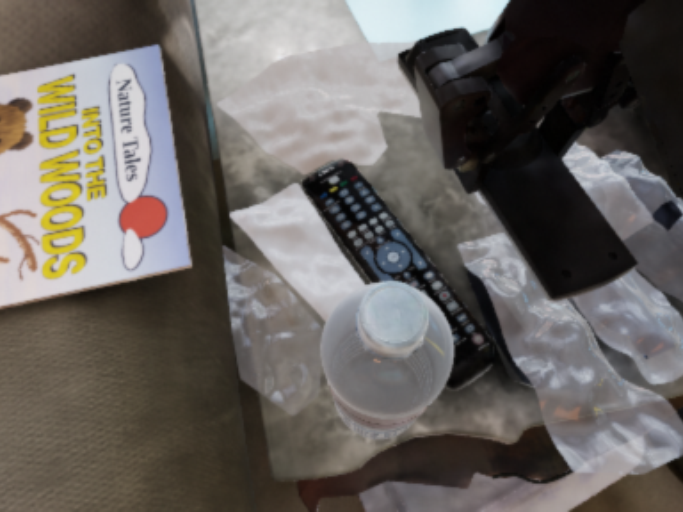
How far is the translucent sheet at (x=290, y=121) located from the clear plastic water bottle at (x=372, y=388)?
approximately 0.309 m

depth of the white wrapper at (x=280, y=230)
approximately 0.395 m

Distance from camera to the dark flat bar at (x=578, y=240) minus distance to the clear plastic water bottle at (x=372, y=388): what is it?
approximately 0.054 m

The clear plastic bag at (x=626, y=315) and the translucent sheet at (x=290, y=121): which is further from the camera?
the translucent sheet

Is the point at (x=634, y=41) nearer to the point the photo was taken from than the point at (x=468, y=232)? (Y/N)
Y

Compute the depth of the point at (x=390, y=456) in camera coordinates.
approximately 0.548 m

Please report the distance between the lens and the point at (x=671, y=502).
approximately 0.849 m

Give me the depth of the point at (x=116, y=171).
approximately 0.280 m

